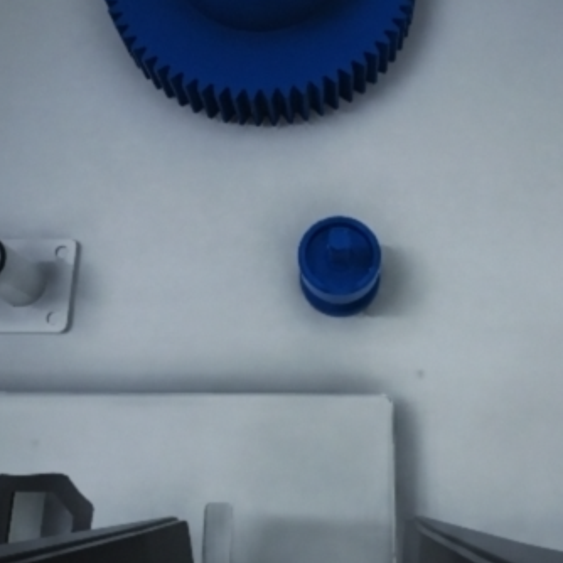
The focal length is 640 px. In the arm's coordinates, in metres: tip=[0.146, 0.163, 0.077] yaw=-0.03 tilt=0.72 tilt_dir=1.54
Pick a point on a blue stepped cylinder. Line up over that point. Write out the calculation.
Blue stepped cylinder: pixel (326, 278)
Going straight down, the gripper lands at: (302, 536)
Gap right in the image ≈ 0.004 m
Gap up in the image ≈ 0.039 m
Image right, in the arm's axes = (cos(yaw), sin(yaw)) = (cos(-0.03), sin(-0.03)) = (1.000, -0.030)
Image up, in the arm's axes = (-sin(yaw), cos(yaw)) = (0.030, 1.000)
Move = gap right * image right + gap up * image up = 0.004 * (1.000, -0.030) + 0.039 * (0.030, 1.000) = (0.005, 0.039) m
New position = tip + move = (0.146, 0.163) + (0.005, 0.039) = (0.151, 0.202) m
Length of the move = sqrt(0.005^2 + 0.039^2) = 0.039 m
Lined up to begin with (within 0.02 m)? 0.039 >= 0.02, so no
